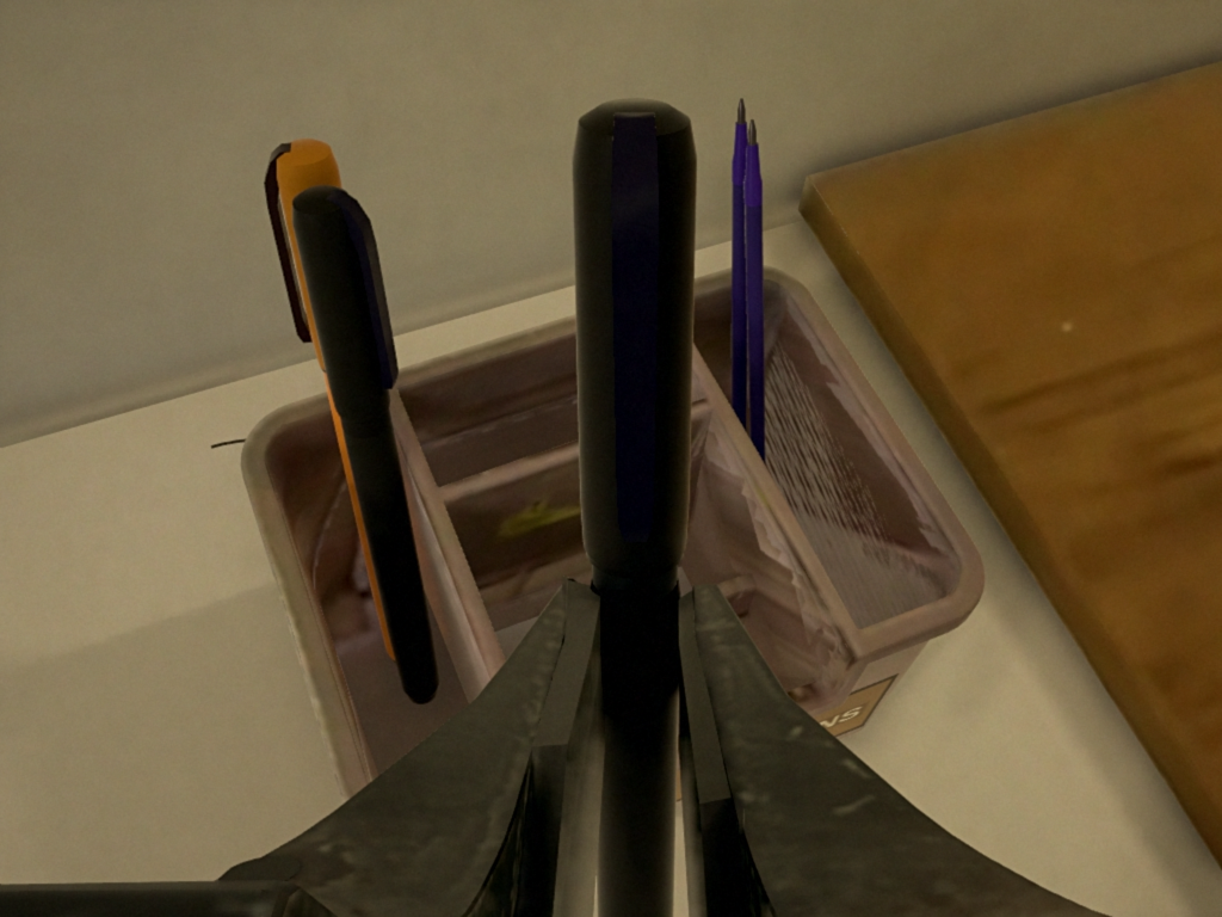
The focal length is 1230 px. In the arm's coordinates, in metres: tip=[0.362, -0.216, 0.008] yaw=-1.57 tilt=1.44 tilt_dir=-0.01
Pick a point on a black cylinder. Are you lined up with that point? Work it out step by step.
Black cylinder: at (645, 225)
Where the gripper would land if it went straight down: (632, 590)
Error right in the picture ≈ -0.003 m
Error up in the picture ≈ 0.013 m
Picture right, in the arm's axes = (cos(yaw), sin(yaw)) = (cos(-1.57), sin(-1.57)) = (0.001, -1.000)
Picture up, in the arm's axes = (-sin(yaw), cos(yaw)) = (1.000, 0.001)
Move = error right × picture right + error up × picture up = -0.003 × (0.001, -1.000) + 0.013 × (1.000, 0.001) = (0.013, 0.003) m
New position = tip + move = (0.362, -0.216) + (0.013, 0.003) = (0.375, -0.213) m
Distance to move = √(0.013² + 0.003²) = 0.013 m
Lined up (within 0.02 m)? 0.013 < 0.02, so yes
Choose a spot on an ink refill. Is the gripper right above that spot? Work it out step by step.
Ink refill: at (758, 342)
Where the gripper would land if it went straight down: (632, 590)
Error right in the picture ≈ 0.036 m
Error up in the picture ≈ 0.119 m
Picture right, in the arm's axes = (cos(yaw), sin(yaw)) = (cos(-1.57), sin(-1.57)) = (0.001, -1.000)
Picture up, in the arm's axes = (-sin(yaw), cos(yaw)) = (1.000, 0.001)
Move = error right × picture right + error up × picture up = 0.036 × (0.001, -1.000) + 0.119 × (1.000, 0.001) = (0.119, -0.036) m
New position = tip + move = (0.362, -0.216) + (0.119, -0.036) = (0.481, -0.252) m
Distance to move = √(0.119² + (-0.036)²) = 0.124 m
Lined up (within 0.02 m)? 0.124 ≥ 0.02, so no
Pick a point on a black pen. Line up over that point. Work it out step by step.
Black pen: at (384, 485)
Where the gripper would land if it went straight down: (632, 590)
Error right in the picture ≈ -0.048 m
Error up in the picture ≈ 0.071 m
Picture right, in the arm's axes = (cos(yaw), sin(yaw)) = (cos(-1.57), sin(-1.57)) = (0.001, -1.000)
Picture up, in the arm's axes = (-sin(yaw), cos(yaw)) = (1.000, 0.001)
Move = error right × picture right + error up × picture up = -0.048 × (0.001, -1.000) + 0.071 × (1.000, 0.001) = (0.071, 0.048) m
New position = tip + move = (0.362, -0.216) + (0.071, 0.048) = (0.433, -0.168) m
Distance to move = √(0.071² + 0.048²) = 0.086 m
Lined up to begin with (within 0.02 m)? 0.086 ≥ 0.02, so no
